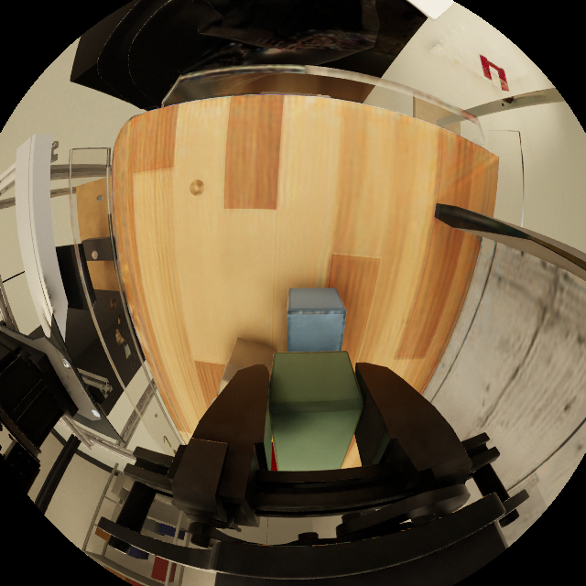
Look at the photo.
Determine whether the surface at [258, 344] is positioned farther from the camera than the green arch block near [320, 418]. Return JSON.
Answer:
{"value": true}
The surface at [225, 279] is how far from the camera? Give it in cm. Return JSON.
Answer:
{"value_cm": 13.1}
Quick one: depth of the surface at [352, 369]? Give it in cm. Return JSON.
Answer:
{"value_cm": 7.7}
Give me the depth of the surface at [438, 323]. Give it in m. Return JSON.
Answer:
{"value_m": 0.144}
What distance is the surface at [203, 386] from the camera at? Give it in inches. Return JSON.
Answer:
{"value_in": 6.6}
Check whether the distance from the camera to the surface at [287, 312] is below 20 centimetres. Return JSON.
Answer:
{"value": true}
